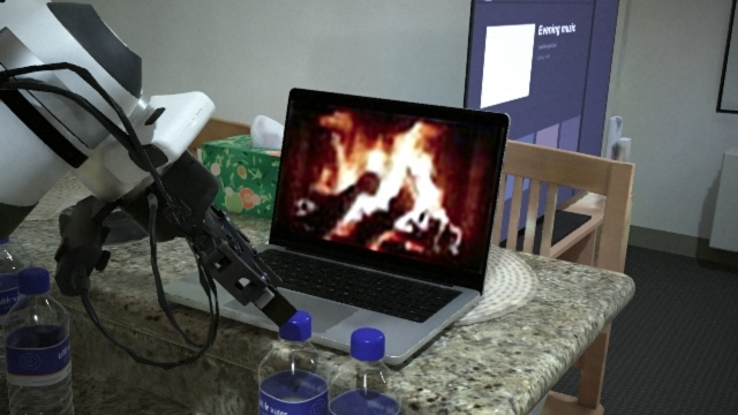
Farther one, the spot at [333, 59] or the wooden chair located at [527, 158]?
the spot at [333, 59]
I want to know how far the spot at [21, 113] is from the camera.
around 20.6 inches
For the log: distance between the spot at [333, 59] and the wooden chair located at [527, 158]?
around 50.1 inches
Depth estimate for the spot at [600, 319], please.
around 38.7 inches
At what distance from the camera does the spot at [111, 283] appear?
around 39.5 inches
Between the spot at [400, 271] and the spot at [138, 46], which is further from where the shot was taken?
the spot at [138, 46]
What's the camera's distance to the spot at [361, 142]?
around 41.7 inches
